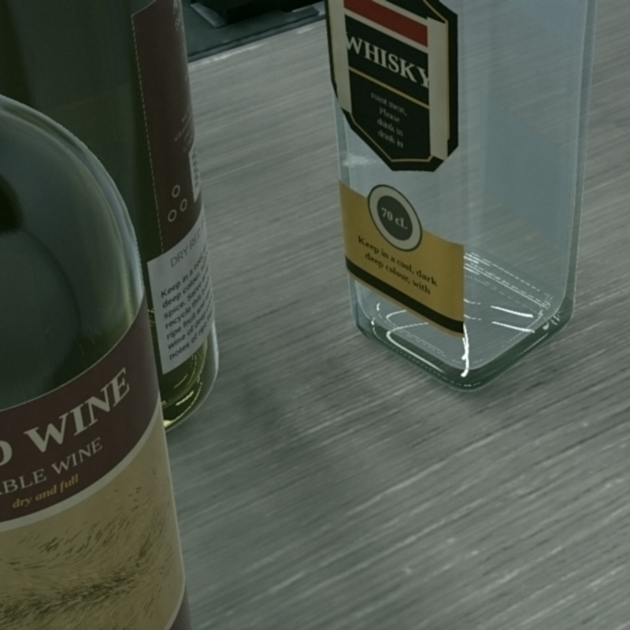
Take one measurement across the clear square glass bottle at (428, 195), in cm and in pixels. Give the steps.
Actual size ≈ 7.9 cm
Edges: (339, 195), (582, 195)
Apparent size = 582 - 339 = 243 px
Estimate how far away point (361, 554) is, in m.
0.54
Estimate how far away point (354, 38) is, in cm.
53.4
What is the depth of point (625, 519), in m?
0.55
